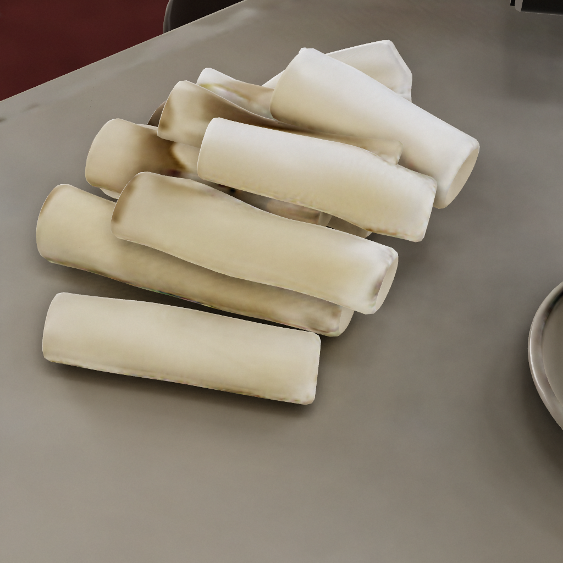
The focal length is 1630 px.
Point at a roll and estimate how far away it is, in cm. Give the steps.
Location: (153, 216)
Opposite edges: (118, 196), (389, 288)
Size in pixels = √((389 − 118)² + (288 − 196)²) = 286 px
Real size ≈ 7.6 cm
Depth = focal length × real size ÷ size in pixels = 1630 × 7.6 ÷ 286 = 43.3 cm
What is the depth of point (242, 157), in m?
0.427
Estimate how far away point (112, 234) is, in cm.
45.1
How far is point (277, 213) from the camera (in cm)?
44.6
